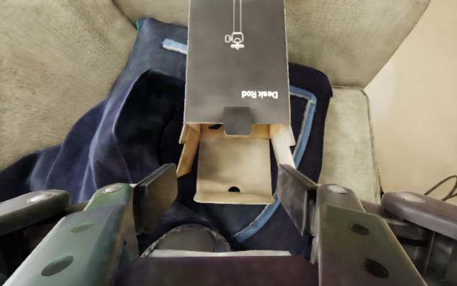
Centering the claw on the long dark box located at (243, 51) means moving it 1in to the right and 4in up.
In the gripper's camera frame, the direction toward pixel (198, 229) is down.
The side-to-side move that centers the gripper on pixel (26, 183) is 8in to the left.
